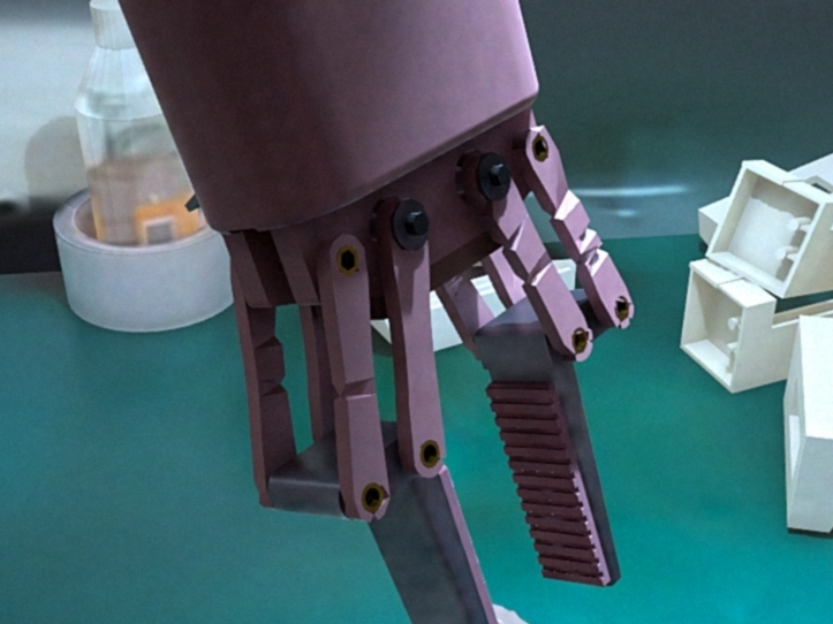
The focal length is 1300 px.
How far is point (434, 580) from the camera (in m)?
0.289
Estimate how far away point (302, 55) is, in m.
0.236
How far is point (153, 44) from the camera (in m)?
0.241
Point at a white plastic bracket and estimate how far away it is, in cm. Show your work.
Position in the image: (756, 221)
Opposite edges: (773, 293), (827, 193)
Apparent span = sqrt((827 - 773)^2 + (293 - 193)^2) = 114 px
True span: about 5.2 cm
Distance = focal length * true span / apparent span = 1300 * 5.2 / 114 = 59.3 cm
